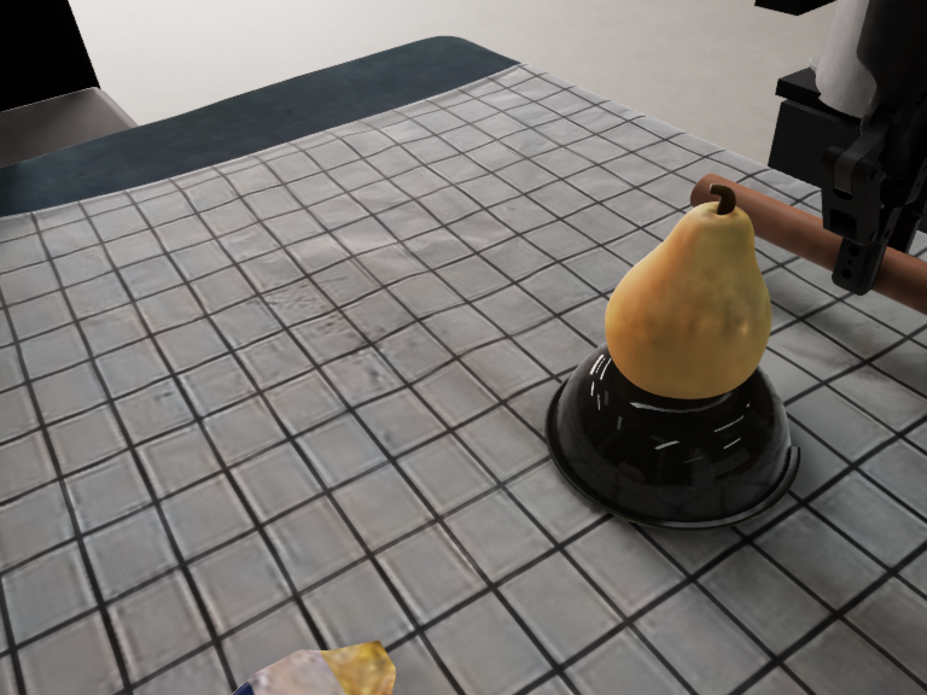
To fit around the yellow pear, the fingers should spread 80 millimetres.
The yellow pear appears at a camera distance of 325 millimetres.
